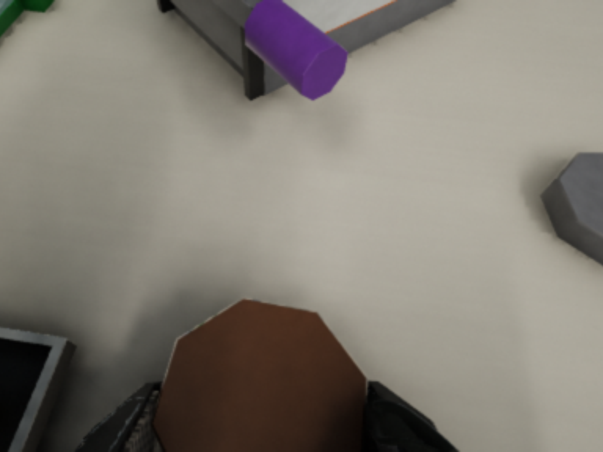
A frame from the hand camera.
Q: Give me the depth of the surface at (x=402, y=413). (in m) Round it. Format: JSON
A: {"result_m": 0.08}
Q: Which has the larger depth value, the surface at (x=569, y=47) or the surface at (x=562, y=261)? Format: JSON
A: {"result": "surface at (x=569, y=47)"}
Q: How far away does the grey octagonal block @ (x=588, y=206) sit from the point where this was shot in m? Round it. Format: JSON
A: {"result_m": 0.15}
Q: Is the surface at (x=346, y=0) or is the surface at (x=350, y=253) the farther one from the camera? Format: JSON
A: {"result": "surface at (x=346, y=0)"}
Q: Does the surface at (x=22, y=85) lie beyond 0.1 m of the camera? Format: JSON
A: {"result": true}
